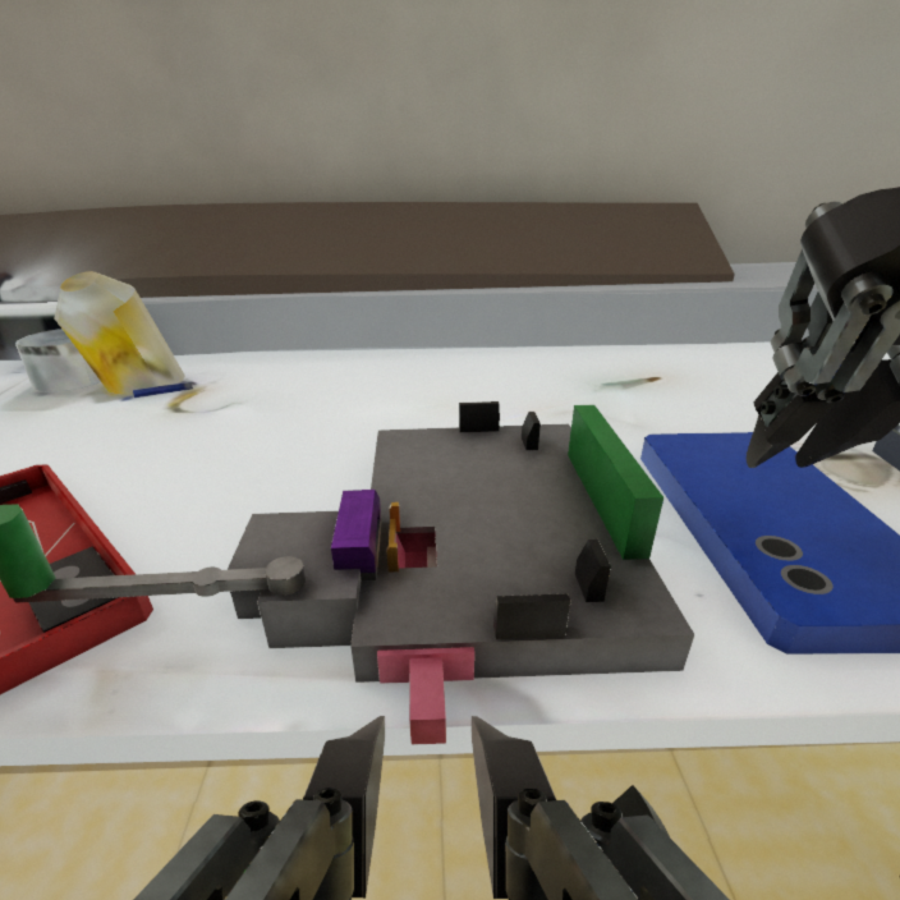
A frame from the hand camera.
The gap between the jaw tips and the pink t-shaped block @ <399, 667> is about 3.7 centimetres.
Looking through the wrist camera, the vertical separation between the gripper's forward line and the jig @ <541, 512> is 6.4 centimetres up.
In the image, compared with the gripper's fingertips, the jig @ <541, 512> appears higher.
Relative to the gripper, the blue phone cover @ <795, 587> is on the right.
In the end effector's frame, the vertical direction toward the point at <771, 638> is up.
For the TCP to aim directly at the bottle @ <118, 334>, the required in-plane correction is 26.0 centimetres left and 21.0 centimetres up.
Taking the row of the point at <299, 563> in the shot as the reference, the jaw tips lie below it.
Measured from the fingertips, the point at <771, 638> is 14.9 centimetres away.
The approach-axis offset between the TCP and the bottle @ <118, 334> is 28.6 centimetres.
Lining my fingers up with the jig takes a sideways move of 5.8 centimetres right.
